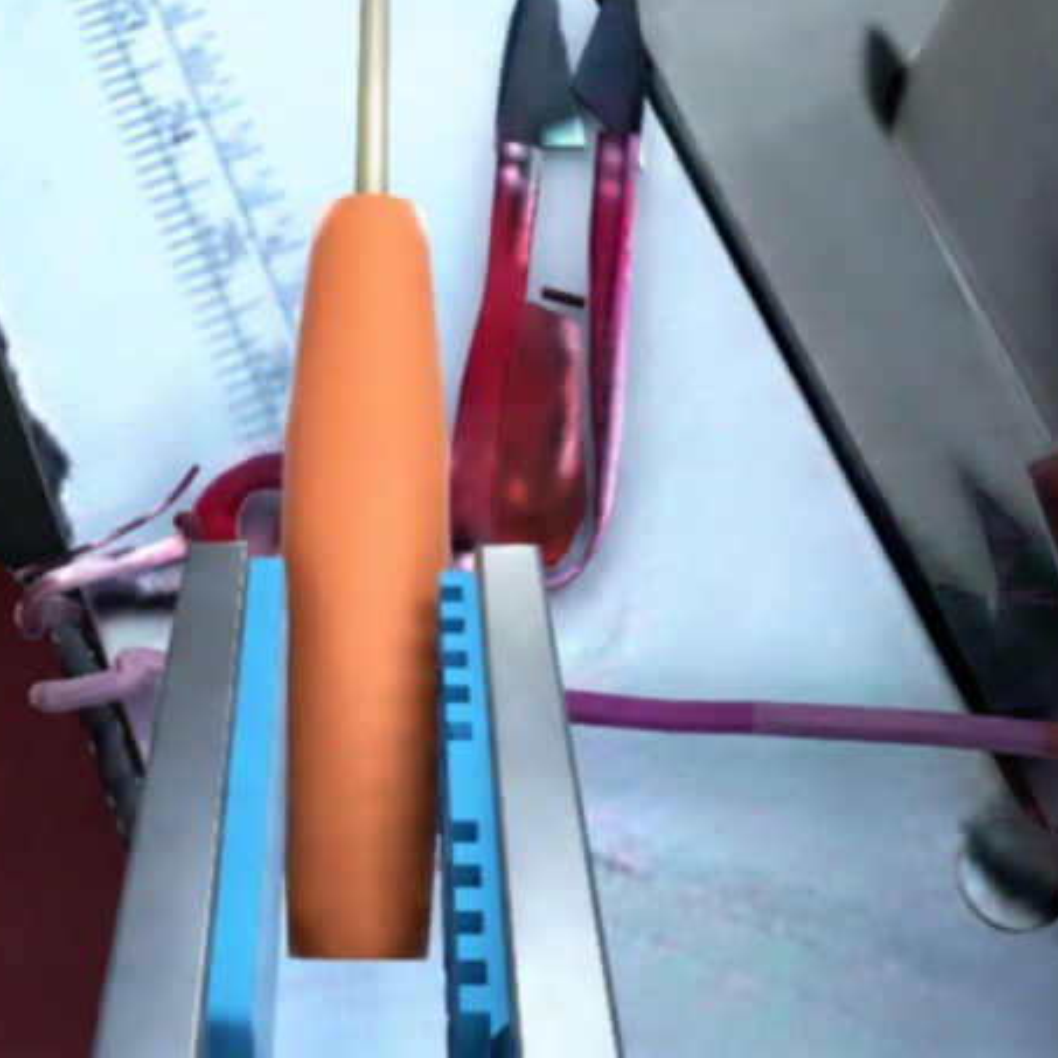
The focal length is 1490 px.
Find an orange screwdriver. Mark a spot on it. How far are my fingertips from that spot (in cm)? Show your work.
Where the fingertips would meet: at (364, 637), depth ≈ 14.2 cm
Orange screwdriver: at (351, 409), depth ≈ 14.2 cm
Ahead = object depth − fingertip depth = 14.2 − 14.2 = 0.0 cm
Right of the fingertips ≈ -0.1 cm
Down from the fingertips ≈ -2.2 cm
Distance = √(ahead² + right² + down²) = √(0.0² + (-0.1)² + (-2.2)²) = 2.2 cm
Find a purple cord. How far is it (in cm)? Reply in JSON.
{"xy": [937, 725], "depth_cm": 19.5}
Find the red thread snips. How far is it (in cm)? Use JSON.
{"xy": [496, 486], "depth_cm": 23.7}
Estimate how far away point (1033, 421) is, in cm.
24.2
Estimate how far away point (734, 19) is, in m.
0.266
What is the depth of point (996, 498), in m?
0.240
